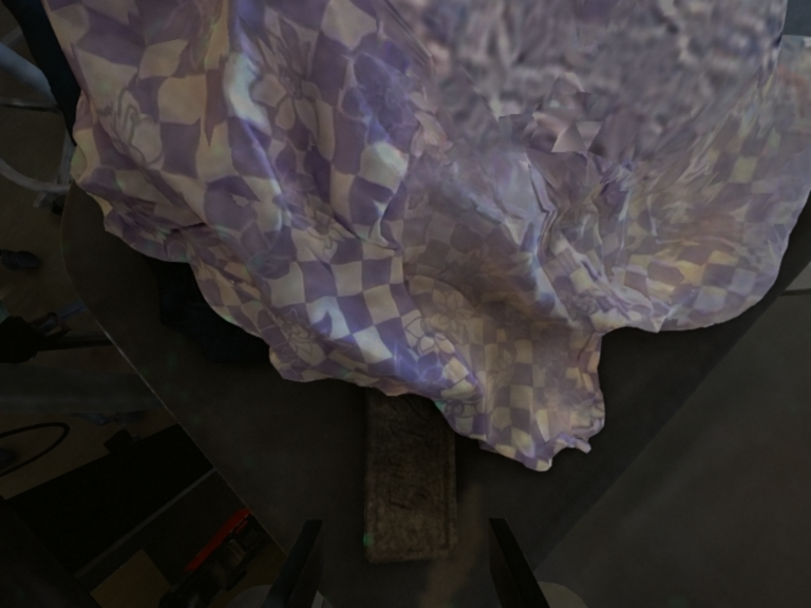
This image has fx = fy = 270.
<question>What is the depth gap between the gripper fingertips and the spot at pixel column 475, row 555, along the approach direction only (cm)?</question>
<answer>approximately 5.9 cm</answer>
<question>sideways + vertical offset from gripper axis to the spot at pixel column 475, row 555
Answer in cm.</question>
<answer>4.5 cm to the right and 5.8 cm down</answer>
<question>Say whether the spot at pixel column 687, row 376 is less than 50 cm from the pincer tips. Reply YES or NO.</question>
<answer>YES</answer>
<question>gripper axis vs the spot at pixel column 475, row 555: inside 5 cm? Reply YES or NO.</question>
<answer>NO</answer>
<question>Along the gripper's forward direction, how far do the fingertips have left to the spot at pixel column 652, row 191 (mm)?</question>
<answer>approximately 29 mm</answer>
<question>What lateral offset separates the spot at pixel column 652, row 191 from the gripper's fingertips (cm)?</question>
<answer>14.6 cm to the right</answer>
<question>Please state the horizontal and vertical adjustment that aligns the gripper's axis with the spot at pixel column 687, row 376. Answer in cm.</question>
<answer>20.5 cm to the right and 5.3 cm up</answer>
